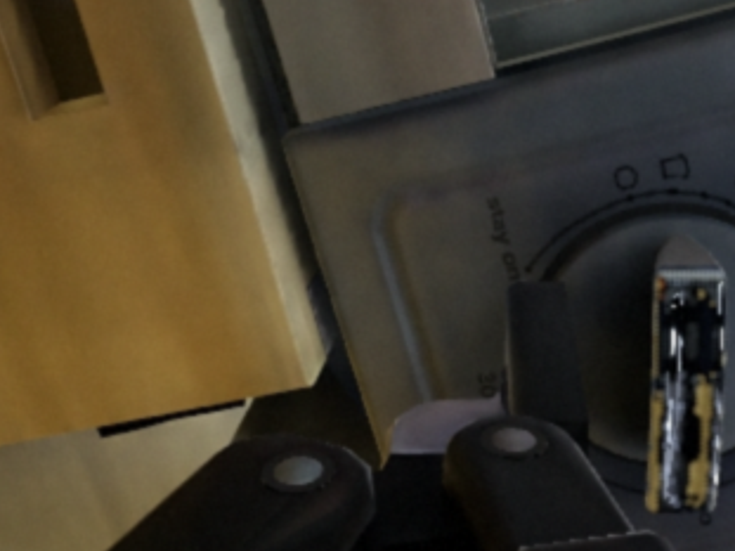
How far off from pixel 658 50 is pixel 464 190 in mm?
31

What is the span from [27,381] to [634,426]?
8.2 centimetres

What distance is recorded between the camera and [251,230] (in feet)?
0.598

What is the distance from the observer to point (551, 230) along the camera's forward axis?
18.5 centimetres

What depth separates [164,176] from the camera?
182 mm

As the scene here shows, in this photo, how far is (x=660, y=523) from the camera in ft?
0.651

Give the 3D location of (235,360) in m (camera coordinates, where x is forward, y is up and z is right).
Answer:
(0.189, -0.011, -0.017)

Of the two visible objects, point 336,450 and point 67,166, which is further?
point 67,166

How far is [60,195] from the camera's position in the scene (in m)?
0.185

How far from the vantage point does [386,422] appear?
199 mm

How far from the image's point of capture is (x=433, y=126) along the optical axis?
0.597 feet

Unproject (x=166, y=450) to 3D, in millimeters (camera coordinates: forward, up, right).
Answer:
(303, -37, -42)

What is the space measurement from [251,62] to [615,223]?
0.175 feet

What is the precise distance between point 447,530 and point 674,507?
2.57 inches

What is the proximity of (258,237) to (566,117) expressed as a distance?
42mm

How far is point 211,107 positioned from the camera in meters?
0.178

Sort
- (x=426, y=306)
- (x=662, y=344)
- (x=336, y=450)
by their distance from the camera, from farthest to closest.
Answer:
(x=426, y=306)
(x=662, y=344)
(x=336, y=450)

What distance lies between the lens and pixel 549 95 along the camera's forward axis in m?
0.178

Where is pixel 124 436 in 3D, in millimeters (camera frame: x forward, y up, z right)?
(285, -32, -48)

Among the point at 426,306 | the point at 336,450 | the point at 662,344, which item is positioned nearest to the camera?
the point at 336,450
